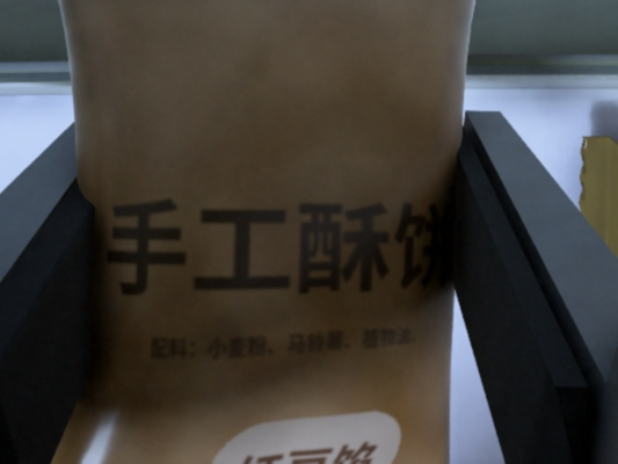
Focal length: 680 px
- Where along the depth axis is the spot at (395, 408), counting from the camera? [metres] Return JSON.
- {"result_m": 0.068}
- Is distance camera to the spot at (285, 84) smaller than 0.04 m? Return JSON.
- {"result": false}
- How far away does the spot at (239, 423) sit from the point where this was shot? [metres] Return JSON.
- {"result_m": 0.061}
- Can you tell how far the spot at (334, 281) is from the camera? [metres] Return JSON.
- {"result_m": 0.062}
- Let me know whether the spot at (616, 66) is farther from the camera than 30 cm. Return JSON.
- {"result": false}
